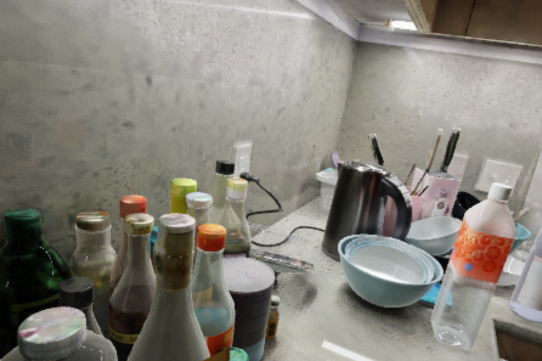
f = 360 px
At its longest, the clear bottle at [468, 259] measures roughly 11.9 inches.
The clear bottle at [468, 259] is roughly 3.6 inches across.
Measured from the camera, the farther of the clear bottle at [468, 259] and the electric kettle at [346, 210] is the electric kettle.
